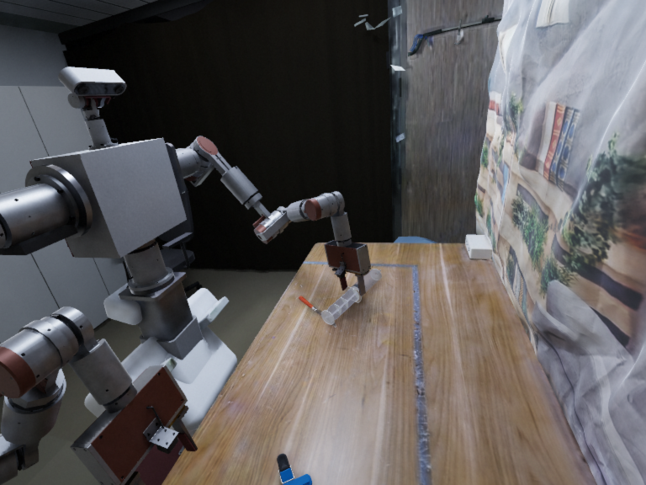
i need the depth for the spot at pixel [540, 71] About 0.745 metres.
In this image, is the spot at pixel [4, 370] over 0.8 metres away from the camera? Nope.
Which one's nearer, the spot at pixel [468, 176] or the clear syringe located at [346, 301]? The clear syringe located at [346, 301].
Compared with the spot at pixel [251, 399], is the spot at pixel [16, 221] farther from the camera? Nope.
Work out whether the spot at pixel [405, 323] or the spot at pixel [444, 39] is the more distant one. The spot at pixel [444, 39].
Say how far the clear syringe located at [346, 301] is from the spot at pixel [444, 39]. About 2.045 metres.
